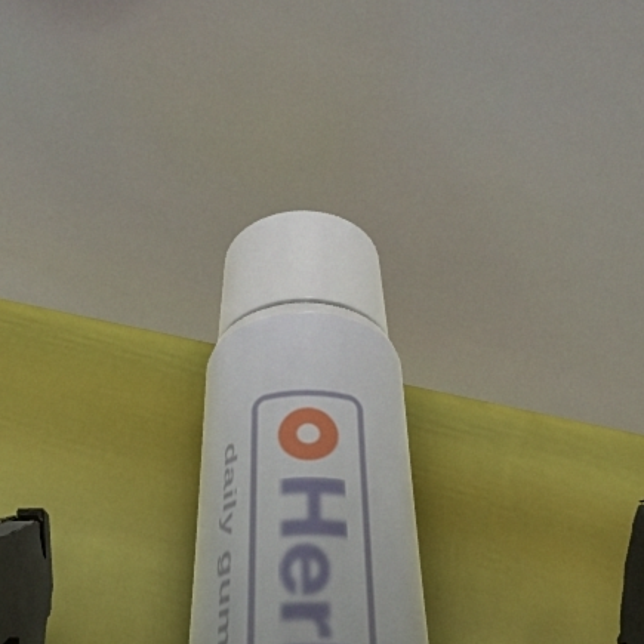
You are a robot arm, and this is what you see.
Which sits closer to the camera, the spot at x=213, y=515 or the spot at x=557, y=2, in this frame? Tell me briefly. The spot at x=213, y=515, it seems.
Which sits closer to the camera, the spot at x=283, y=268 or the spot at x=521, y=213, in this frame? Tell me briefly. The spot at x=283, y=268, it seems.
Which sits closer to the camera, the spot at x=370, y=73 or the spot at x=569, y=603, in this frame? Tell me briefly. The spot at x=569, y=603, it seems.
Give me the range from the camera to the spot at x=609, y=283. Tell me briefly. 9.5 inches, roughly.
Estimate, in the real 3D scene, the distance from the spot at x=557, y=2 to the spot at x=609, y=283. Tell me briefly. Somewhere around 2.8 inches.
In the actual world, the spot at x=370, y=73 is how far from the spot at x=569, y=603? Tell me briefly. Around 5.3 inches, point to point.
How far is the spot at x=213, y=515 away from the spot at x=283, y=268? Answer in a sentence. I'd say 1.5 inches.
